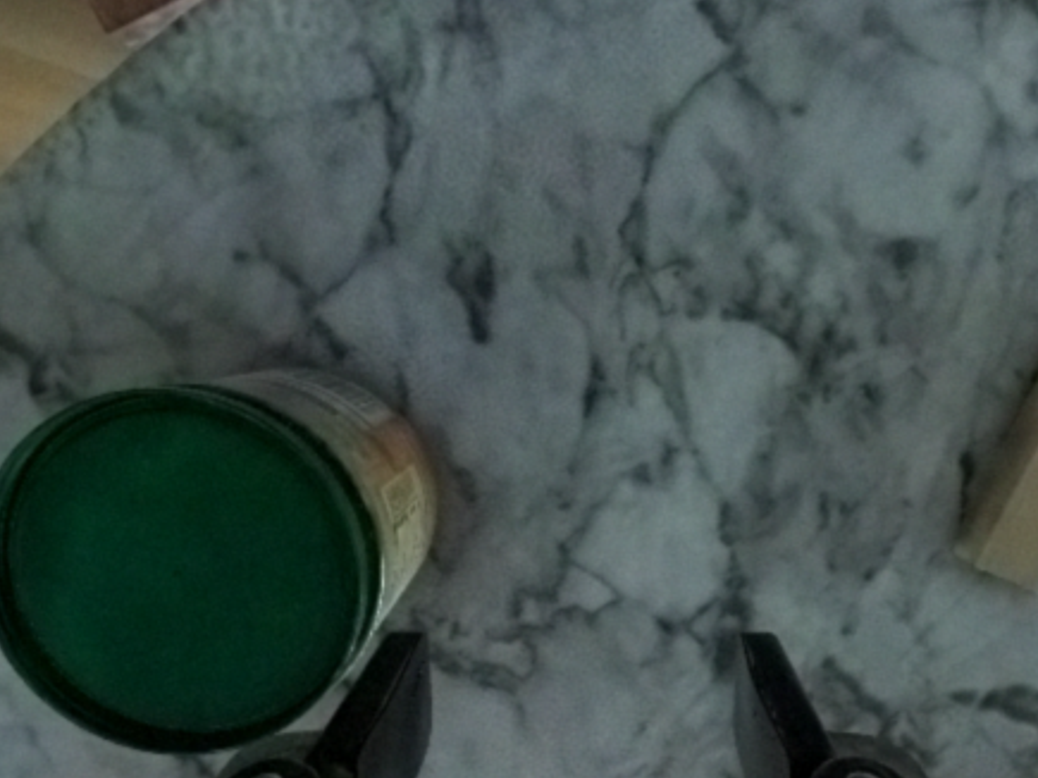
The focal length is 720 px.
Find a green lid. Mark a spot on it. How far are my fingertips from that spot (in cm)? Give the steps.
Where the fingertips would meet: pixel (580, 665), depth ≈ 13.3 cm
Green lid: pixel (225, 607), depth ≈ 16.6 cm
Forward = object depth − fingertip depth = 16.6 − 13.3 = 3.3 cm
Right of the fingertips ≈ -8.3 cm
Down from the fingertips ≈ -0.3 cm
Distance = √(forward² + right² + down²) = √(3.3² + (-8.3)² + (-0.3)²) = 8.9 cm
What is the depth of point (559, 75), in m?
0.210
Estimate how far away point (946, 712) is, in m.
0.245
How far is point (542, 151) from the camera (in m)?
0.214
